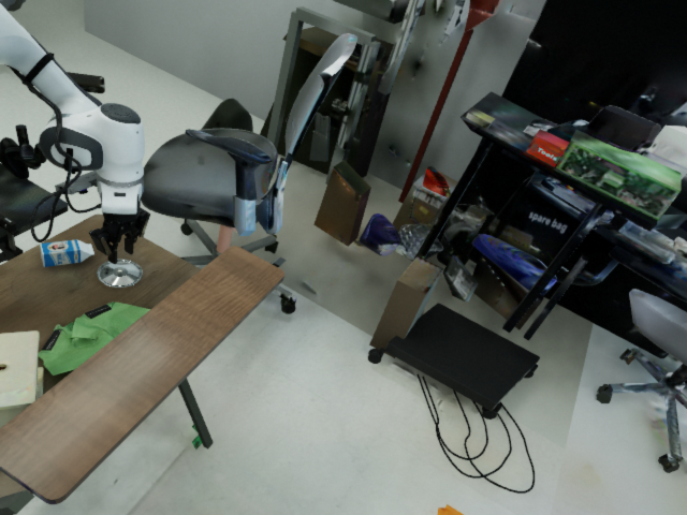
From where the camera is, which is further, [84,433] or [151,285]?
[151,285]

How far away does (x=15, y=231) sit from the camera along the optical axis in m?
1.24

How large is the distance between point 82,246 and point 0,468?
1.963 feet

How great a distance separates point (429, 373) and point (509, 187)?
108.2 centimetres

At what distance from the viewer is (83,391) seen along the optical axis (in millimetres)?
868

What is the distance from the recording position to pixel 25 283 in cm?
116.2

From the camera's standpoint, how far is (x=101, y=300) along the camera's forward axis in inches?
46.48

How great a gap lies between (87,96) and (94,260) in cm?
38.6

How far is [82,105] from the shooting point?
41.37 inches

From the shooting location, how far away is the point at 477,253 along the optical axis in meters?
2.40

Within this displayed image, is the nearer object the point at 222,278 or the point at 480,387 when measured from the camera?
the point at 222,278

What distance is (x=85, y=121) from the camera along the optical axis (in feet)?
3.24

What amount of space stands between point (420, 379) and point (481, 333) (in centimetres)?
36.1

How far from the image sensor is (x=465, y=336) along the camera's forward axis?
2.29m

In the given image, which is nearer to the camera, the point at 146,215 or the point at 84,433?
the point at 84,433

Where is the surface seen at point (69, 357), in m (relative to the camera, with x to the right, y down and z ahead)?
(-0.527, 0.193, 1.042)

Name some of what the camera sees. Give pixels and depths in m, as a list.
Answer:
- steel pot lid (111, 274): 1.238 m
- milk carton (63, 258): 1.218 m

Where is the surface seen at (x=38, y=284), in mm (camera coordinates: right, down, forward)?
(-659, 59, 1169)
